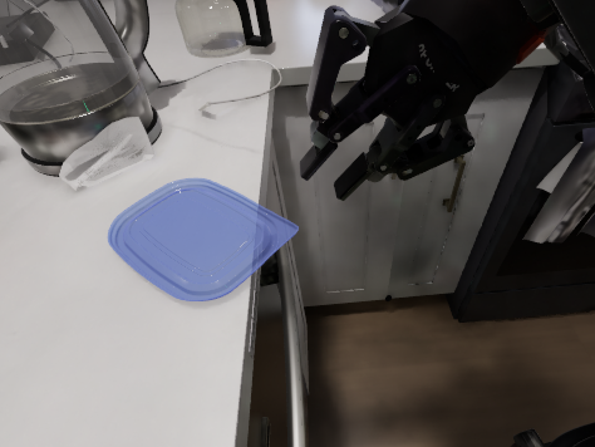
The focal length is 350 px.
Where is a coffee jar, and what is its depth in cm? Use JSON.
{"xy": [216, 8], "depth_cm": 56.1}
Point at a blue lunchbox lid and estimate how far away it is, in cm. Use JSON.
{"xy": [195, 261], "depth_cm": 29.8}
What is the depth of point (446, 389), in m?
1.106
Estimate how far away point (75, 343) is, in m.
0.260
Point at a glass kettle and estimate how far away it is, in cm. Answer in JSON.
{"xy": [60, 48], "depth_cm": 32.7}
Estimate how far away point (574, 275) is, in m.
1.053
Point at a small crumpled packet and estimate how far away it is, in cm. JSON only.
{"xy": [133, 141], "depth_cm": 40.8}
